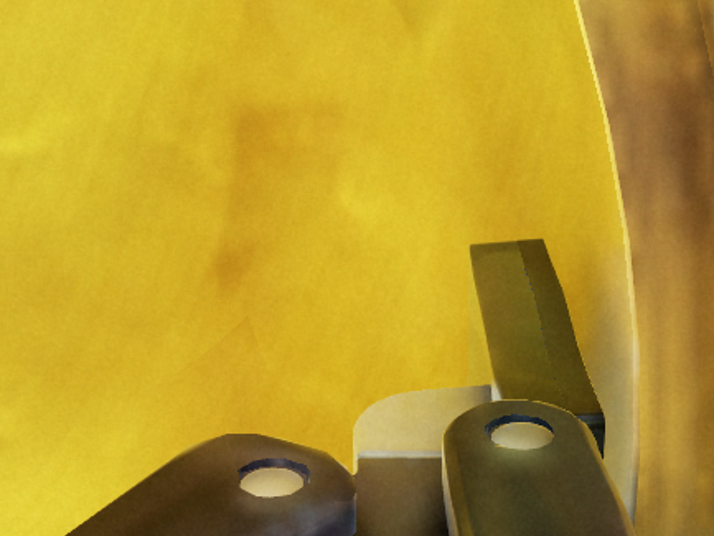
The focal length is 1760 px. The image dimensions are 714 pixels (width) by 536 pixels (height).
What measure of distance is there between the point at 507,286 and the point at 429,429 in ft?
0.077

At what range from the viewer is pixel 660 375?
0.120 metres

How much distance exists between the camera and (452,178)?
0.683 feet

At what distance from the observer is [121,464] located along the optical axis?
0.262 metres

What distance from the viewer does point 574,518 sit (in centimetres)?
11.6

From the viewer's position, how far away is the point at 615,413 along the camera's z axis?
15.4 cm

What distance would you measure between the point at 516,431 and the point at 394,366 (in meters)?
0.094

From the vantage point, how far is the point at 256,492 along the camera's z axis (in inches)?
4.74

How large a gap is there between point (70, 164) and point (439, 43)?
8.3 cm

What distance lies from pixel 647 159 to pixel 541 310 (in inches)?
1.73

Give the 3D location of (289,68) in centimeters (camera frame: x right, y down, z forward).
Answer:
(-0.9, -2.7, 23.6)

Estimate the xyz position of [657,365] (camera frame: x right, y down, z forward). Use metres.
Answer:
(0.020, 0.007, 0.120)

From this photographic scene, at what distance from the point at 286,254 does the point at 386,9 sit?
42mm

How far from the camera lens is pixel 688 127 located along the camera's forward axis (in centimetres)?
10.9

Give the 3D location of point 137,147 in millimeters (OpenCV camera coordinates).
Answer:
(-33, -18, 261)

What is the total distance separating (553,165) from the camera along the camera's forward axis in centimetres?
18.0

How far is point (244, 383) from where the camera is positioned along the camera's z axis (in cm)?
24.8
